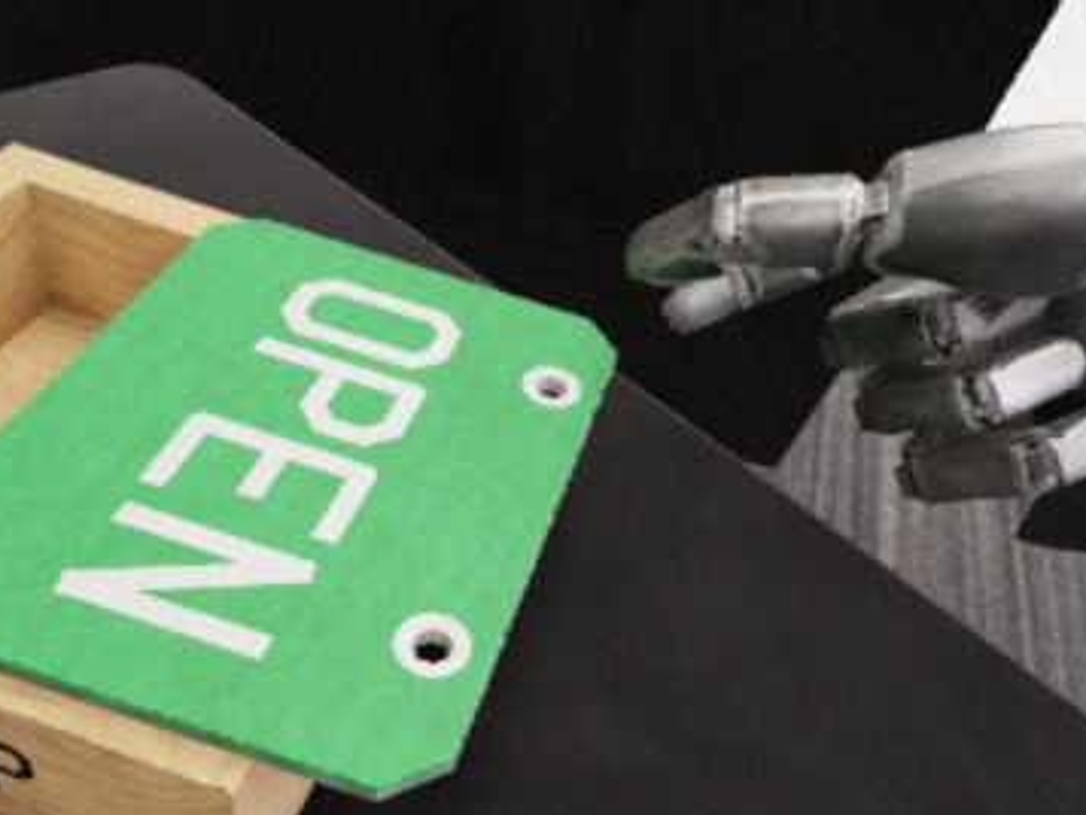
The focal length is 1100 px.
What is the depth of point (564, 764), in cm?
30.0
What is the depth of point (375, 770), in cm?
21.9
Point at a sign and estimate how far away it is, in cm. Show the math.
Pixel: (260, 478)
Edge pixels: (24, 404), (529, 577)
Apparent span = √((529 − 24)² + (577 − 404)²) = 534 px
Physical span ≈ 13.2 cm
Depth = focal length × physical span / apparent span = 1100 × 13.2 / 534 = 27.2 cm
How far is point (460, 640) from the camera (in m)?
0.245
